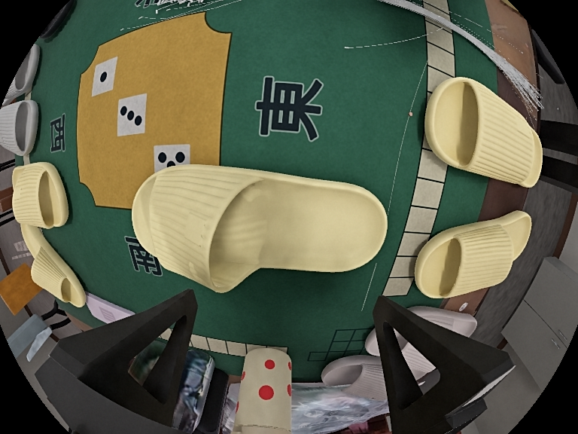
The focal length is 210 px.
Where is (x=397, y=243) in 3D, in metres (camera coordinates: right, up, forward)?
(0.122, -0.030, 0.217)

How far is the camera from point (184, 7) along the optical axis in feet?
0.40

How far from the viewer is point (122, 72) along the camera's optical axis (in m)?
0.15

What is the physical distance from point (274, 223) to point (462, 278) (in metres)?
0.22

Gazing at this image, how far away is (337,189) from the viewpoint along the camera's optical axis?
0.554 feet

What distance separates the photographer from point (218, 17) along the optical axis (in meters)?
0.13

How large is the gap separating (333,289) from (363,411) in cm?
27.7

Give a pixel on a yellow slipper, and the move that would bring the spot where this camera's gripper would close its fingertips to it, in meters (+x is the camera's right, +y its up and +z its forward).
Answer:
[479,252], offset (0.211, 0.008, 0.060)

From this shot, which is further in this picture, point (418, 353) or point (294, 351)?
point (294, 351)

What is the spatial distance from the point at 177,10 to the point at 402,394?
0.35 metres

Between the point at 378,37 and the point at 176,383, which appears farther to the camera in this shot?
the point at 378,37

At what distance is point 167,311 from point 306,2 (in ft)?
0.85

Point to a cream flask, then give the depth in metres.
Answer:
(275, 372), 0.238 metres

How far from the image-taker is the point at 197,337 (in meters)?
0.28

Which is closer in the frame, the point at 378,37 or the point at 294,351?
the point at 378,37

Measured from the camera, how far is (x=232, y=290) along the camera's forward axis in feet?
0.79

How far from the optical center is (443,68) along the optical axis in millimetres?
145

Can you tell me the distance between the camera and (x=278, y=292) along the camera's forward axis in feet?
0.79

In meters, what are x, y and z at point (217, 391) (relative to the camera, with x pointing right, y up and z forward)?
(-0.125, -0.305, 0.269)
